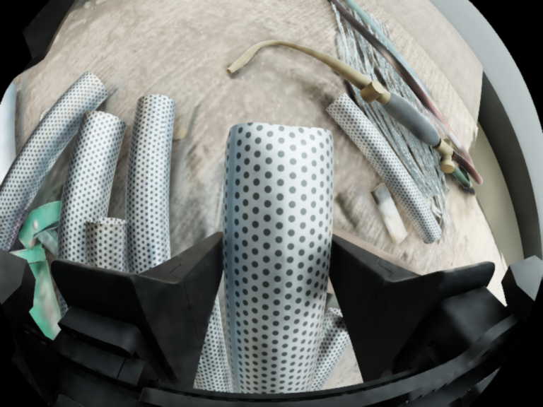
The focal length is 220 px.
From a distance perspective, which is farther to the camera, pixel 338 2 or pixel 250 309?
pixel 338 2

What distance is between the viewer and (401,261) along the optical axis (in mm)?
221

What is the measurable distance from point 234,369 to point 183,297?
0.071m

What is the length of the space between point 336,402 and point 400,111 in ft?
1.005

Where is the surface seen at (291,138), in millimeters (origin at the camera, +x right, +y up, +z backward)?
(7, 24, -79)

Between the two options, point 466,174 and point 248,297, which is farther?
point 466,174

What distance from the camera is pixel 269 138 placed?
0.257 ft

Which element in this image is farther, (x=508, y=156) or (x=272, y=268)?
(x=508, y=156)

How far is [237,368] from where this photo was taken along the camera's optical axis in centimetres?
9.1

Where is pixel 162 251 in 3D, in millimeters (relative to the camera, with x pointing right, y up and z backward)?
(-94, -42, -174)

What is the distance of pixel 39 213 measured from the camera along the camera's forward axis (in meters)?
0.140

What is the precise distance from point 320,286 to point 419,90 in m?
0.322

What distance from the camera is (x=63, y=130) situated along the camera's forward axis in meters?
0.147

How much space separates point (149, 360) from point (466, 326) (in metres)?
0.077

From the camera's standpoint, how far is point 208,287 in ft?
0.259

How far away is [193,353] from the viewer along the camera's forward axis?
0.203ft

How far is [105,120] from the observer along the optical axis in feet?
0.513
